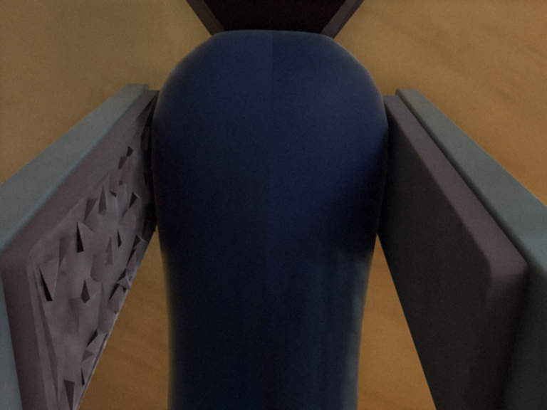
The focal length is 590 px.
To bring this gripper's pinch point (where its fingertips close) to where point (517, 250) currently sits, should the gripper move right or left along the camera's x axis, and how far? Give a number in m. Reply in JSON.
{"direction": "right", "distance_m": 0.019}

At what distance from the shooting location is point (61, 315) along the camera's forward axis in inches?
1.97

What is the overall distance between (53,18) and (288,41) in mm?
74

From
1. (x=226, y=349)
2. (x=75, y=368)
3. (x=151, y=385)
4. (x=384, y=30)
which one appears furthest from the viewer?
(x=151, y=385)

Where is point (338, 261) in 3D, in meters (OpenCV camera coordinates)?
(0.008, 0.007, 0.075)

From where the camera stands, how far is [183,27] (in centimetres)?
12.6

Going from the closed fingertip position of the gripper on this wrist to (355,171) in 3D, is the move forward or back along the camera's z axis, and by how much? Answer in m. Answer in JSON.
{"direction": "back", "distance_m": 0.023}

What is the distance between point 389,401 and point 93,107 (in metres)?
0.101

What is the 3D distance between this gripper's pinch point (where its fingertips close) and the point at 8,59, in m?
0.069

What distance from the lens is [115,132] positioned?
71 mm

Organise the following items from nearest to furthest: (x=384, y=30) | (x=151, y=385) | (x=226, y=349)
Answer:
1. (x=226, y=349)
2. (x=384, y=30)
3. (x=151, y=385)

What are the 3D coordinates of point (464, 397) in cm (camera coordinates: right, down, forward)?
(1.6, 1.6, 4.8)

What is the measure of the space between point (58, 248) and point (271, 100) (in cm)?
3.1

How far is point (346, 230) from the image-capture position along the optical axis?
74 mm

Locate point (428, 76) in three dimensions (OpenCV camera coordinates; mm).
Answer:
(34, -28, 129)

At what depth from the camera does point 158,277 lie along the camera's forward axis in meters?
0.140

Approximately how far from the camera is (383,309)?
0.142m

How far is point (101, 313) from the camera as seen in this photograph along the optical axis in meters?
0.062

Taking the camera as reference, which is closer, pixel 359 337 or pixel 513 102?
pixel 359 337

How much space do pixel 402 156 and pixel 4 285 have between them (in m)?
0.048

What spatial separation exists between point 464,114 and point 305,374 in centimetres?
7.9

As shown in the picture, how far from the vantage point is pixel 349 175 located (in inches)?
2.85

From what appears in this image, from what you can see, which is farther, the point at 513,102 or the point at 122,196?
the point at 513,102

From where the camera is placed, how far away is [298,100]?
2.76 inches

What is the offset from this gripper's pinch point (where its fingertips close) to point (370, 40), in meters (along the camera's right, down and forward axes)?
(0.021, -0.026, 0.031)

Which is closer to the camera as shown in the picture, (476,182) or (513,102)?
(476,182)
